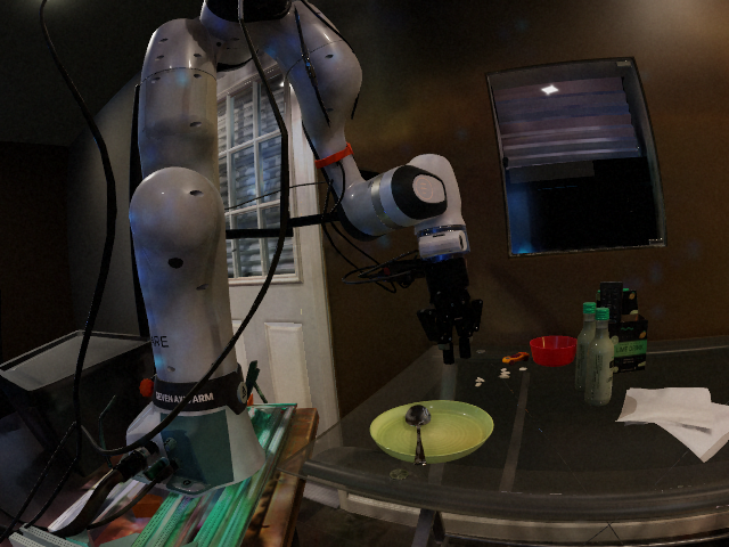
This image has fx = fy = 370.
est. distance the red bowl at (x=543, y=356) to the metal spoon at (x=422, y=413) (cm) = 35.1
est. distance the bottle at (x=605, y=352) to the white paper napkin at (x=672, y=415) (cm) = 15.9
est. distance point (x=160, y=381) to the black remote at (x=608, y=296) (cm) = 79.8
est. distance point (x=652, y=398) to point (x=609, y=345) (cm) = 13.8
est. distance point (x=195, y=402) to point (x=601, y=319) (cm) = 60.4
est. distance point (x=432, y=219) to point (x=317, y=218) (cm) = 45.1
